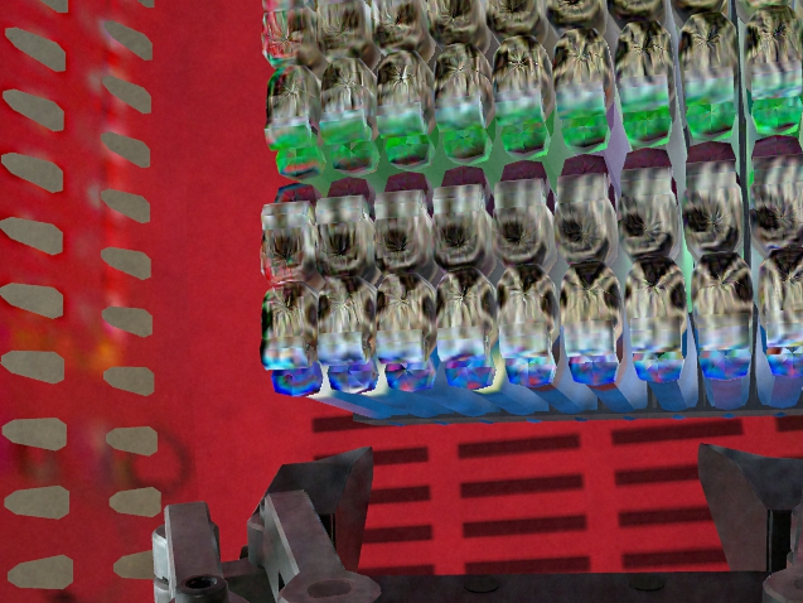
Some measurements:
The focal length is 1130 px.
Pixel (x=448, y=485) is the target. How far do I shift sideways and vertically to align? Measure in inches. Round it. Just the number. Count right and up as positive.
=> (-1, -1)
Looking at the gripper, is pixel (x=381, y=370) off to its left or its right?
=> left
From the wrist camera view, is pixel (x=39, y=194) on the gripper's left side? Reply YES or NO.
=> YES
In the approach direction, what's the distance between the fingertips and pixel (x=448, y=485)? Measure in inches. Round it. Just the number.
=> 3
Find how much pixel (x=39, y=194) is above or below the end effector axis, per the wrist camera. Measure in inches. Round it. Just the number. Count up as positive.
=> 2
